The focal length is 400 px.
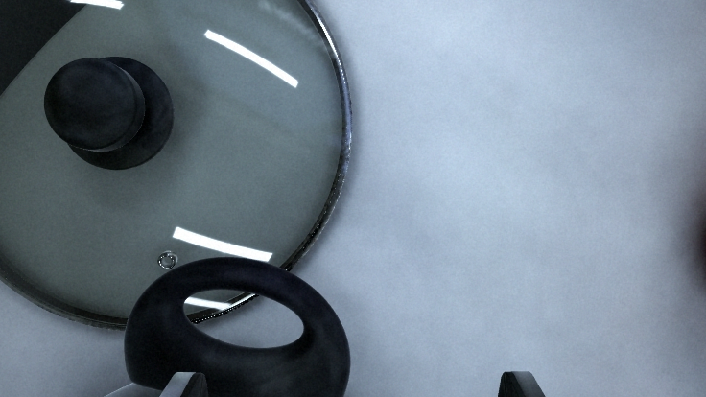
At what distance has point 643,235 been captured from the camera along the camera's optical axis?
250 mm

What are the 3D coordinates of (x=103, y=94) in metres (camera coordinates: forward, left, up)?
(0.188, 0.116, 0.048)

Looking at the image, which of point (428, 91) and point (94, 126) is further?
point (428, 91)

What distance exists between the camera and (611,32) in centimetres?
25.2

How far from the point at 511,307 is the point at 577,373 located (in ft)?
0.192

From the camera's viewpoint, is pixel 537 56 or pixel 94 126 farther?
pixel 537 56

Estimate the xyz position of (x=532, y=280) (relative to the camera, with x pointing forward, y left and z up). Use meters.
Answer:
(0.249, -0.112, -0.051)

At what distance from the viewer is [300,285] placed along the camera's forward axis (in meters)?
0.136

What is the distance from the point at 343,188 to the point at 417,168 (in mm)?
47

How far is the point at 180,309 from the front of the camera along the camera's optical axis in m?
0.140

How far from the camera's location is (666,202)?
0.251m

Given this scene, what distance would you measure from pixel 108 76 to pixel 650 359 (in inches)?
13.56

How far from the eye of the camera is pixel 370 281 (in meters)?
0.248

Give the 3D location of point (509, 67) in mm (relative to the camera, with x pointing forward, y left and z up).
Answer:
(251, -98, 82)

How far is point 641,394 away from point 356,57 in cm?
27.5

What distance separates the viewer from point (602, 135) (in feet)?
0.824

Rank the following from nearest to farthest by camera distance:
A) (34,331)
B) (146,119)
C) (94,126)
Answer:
(94,126) → (146,119) → (34,331)

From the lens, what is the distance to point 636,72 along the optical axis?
0.252 metres

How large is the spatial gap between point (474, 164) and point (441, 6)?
3.97 inches

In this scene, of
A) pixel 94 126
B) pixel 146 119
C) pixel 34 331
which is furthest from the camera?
pixel 34 331

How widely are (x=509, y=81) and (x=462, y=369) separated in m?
0.181

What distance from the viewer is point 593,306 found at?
0.818 feet

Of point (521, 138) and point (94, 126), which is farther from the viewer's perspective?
point (521, 138)
